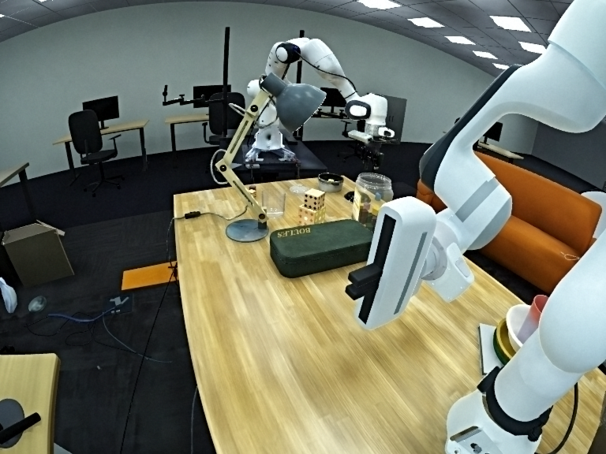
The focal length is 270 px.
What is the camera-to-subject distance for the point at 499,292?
693mm

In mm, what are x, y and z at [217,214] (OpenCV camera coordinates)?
(-316, -45, 978)

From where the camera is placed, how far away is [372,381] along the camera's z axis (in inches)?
18.33

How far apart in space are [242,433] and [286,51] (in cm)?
125.5

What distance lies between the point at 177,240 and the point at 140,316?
0.933 metres

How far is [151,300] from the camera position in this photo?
1.522m

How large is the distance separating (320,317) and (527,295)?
85.90 inches

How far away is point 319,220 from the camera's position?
96.7 centimetres

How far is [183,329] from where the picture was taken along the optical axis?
137.0 centimetres

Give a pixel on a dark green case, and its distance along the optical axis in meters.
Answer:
[289, 248], 0.724 meters

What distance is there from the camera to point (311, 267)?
0.730 metres

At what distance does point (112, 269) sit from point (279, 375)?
188.1 cm

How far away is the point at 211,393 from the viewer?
0.418m

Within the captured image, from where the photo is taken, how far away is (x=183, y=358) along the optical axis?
1.208 meters

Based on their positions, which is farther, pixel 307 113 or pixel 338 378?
pixel 307 113

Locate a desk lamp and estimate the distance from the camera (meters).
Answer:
(302, 102), 0.653 meters

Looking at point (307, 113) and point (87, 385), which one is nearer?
point (307, 113)

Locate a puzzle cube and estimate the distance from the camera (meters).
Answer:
(313,195), 0.917 meters

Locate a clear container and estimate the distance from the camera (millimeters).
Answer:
(275, 199), 964 millimeters

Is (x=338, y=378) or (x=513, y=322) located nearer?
(x=338, y=378)

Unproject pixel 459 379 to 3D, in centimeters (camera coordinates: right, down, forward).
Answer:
(33.1, 32.3, 45.2)
